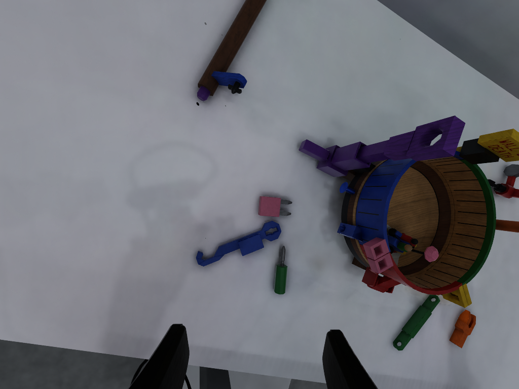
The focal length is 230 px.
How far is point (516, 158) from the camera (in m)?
0.275
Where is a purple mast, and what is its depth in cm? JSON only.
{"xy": [397, 147], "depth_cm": 24.2}
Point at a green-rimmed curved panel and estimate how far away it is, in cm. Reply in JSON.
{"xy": [469, 183], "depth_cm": 33.8}
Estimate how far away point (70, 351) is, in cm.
94.3
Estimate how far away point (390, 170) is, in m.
0.300
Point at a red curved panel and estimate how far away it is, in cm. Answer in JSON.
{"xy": [378, 265], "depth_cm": 27.6}
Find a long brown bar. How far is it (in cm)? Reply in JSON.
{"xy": [233, 35], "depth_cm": 32.4}
